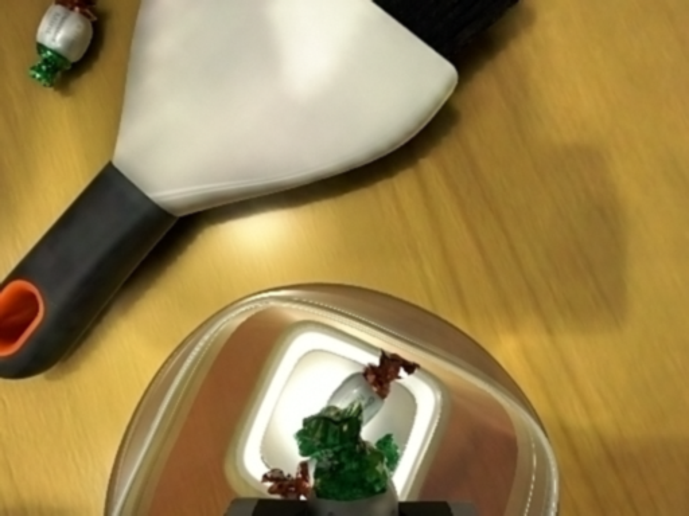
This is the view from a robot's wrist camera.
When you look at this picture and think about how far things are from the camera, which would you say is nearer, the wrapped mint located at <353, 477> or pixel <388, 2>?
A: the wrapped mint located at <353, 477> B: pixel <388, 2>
A
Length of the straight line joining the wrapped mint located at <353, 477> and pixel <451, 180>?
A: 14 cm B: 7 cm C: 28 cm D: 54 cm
A
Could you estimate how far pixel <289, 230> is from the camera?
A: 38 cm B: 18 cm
B
